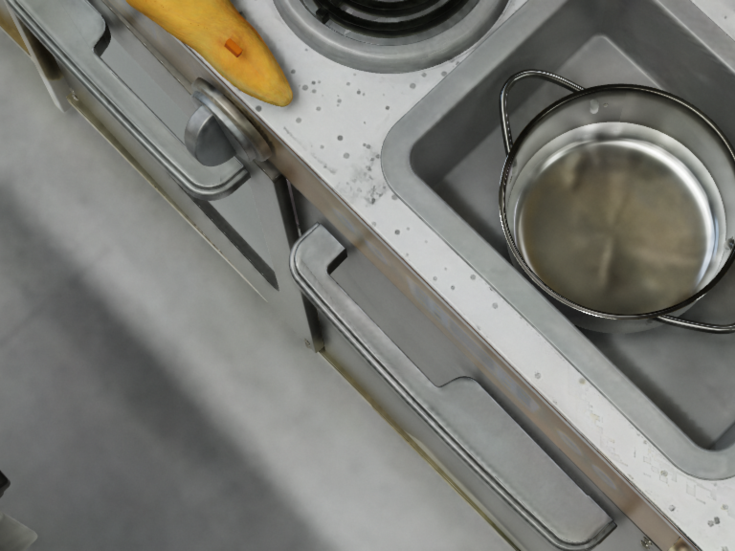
Of the oven knob at pixel [205, 141] and the point at [284, 471], which sits deeper in the scene?
A) the oven knob at pixel [205, 141]
B) the point at [284, 471]
=> B)
From where the camera stands, is the point at [345, 463] or the point at [481, 245] closer?
A) the point at [345, 463]
B) the point at [481, 245]
=> B)
Estimate the camera's range to the silver metal pot at pixel [647, 234].
A) 53 cm
B) 25 cm
C) 12 cm
D) 113 cm
=> D)
Could you check if the point at [635, 145] is closer to the camera than 200 cm?
A) Yes
B) No
=> A)
Please tell me the depth of the point at [608, 244] as seen from the camera.
A) 113 cm
B) 77 cm
=> A)
If I'm looking through this camera, how far away is the point at [632, 478]?
A) 49 cm
B) 218 cm
C) 103 cm
D) 461 cm
=> C)
How far are the oven knob at pixel [205, 141] and the silver metal pot at pixel [647, 234] from each other?
A) 25 cm
B) 111 cm
C) 52 cm
=> A)
What's the distance to the point at [615, 164] from the camera position?
A) 114 cm
B) 313 cm
C) 189 cm
D) 69 cm
=> A)
